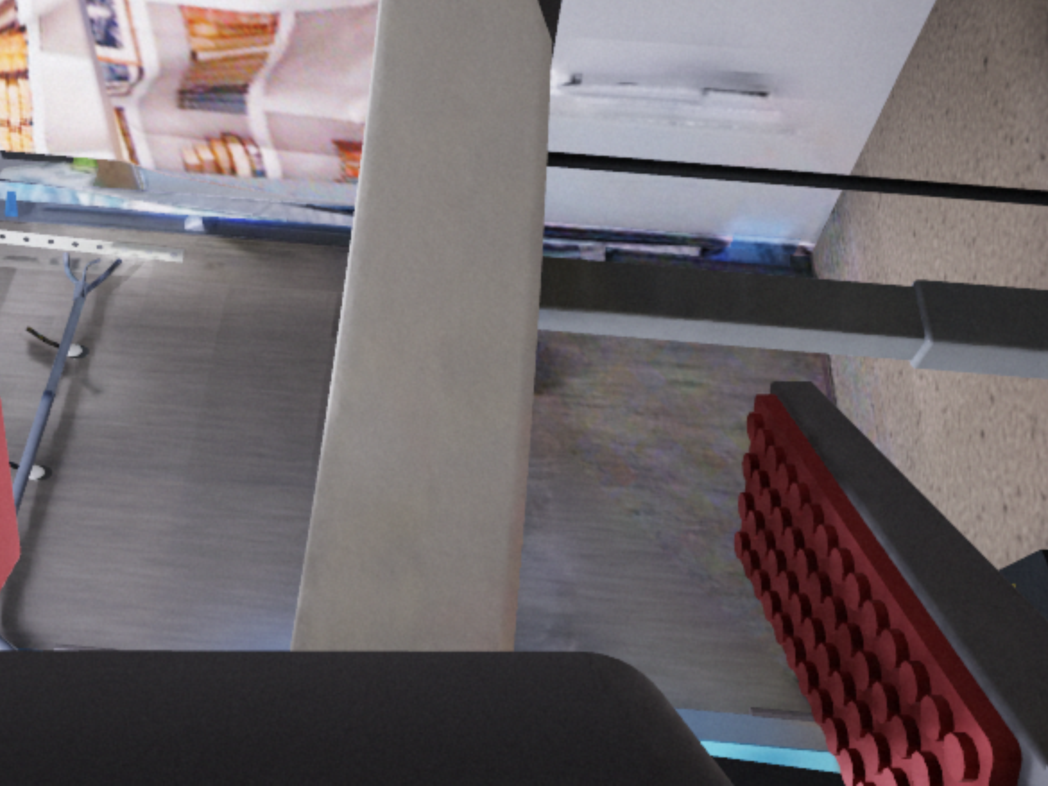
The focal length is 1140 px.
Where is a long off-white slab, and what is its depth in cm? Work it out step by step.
Location: (464, 162)
Opposite edges: (356, 201), (544, 218)
Size in pixels = sqrt((544 - 356)^2 + (218 - 201)^2) = 189 px
Real size ≈ 2.1 cm
Depth = focal length * real size / size in pixels = 1140 * 2.1 / 189 = 12.7 cm
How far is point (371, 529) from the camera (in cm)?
11.1
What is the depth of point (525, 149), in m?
0.127
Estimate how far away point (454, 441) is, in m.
0.114
